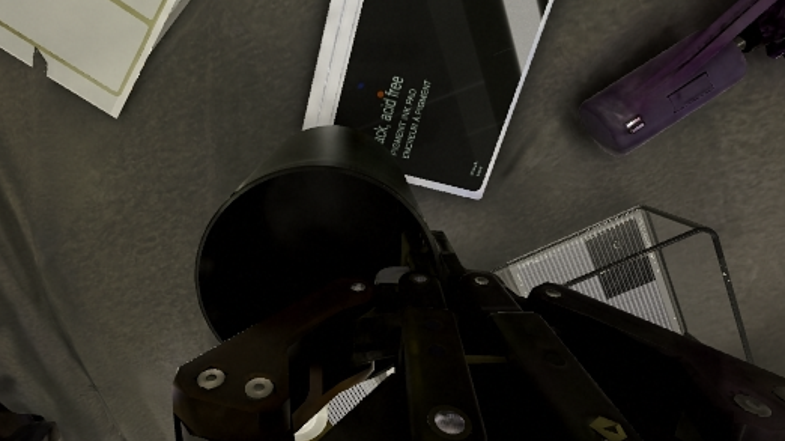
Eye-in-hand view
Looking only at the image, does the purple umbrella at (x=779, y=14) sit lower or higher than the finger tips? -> Higher
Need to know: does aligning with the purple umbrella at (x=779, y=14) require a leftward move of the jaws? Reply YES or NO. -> NO
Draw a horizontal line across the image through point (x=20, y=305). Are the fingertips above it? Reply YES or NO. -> YES
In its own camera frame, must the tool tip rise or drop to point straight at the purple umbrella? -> Up
